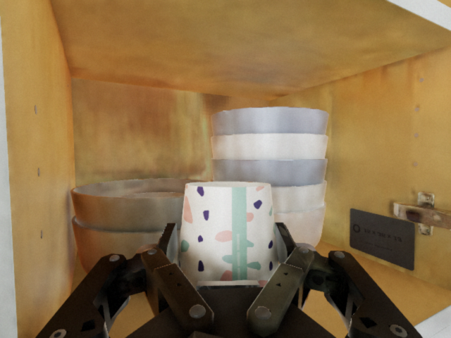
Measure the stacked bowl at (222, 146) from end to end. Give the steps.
Real size ~ 15.7 cm
Opposite edges: (211, 146), (326, 146)
Size in the image = 326 - 211 = 115 px
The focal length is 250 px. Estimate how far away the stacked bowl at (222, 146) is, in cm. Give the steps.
Distance from the camera = focal length * real size / size in the image = 250 * 15.7 / 115 = 34.1 cm
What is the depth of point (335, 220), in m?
0.39
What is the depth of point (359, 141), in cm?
35.1
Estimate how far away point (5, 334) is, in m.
0.08
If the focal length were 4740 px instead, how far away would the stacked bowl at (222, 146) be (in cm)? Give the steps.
Distance from the camera = focal length * real size / size in the image = 4740 * 15.7 / 115 = 647.1 cm
